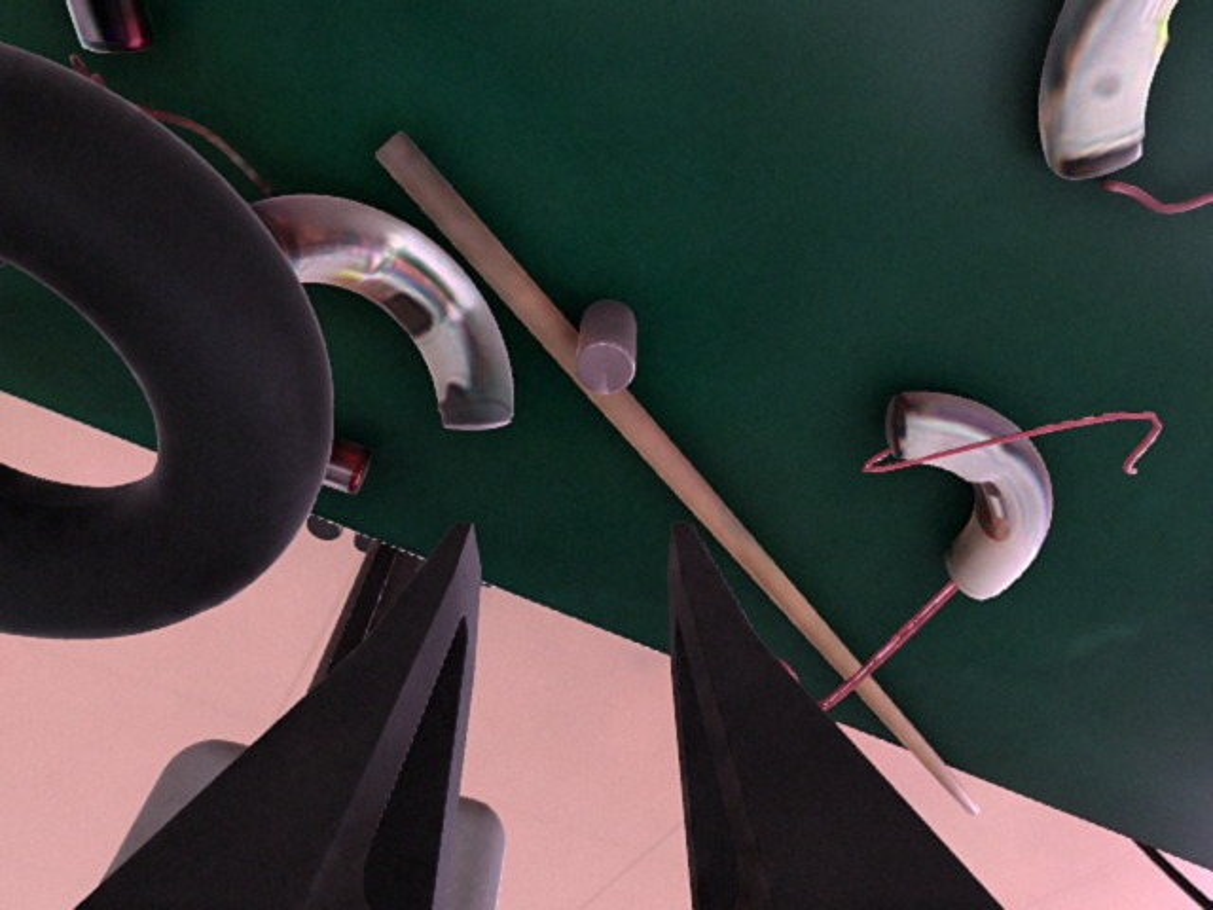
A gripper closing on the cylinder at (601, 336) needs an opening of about 0.010 m.
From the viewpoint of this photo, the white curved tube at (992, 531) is 0.168 m away.
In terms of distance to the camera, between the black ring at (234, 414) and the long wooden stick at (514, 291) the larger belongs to the long wooden stick.
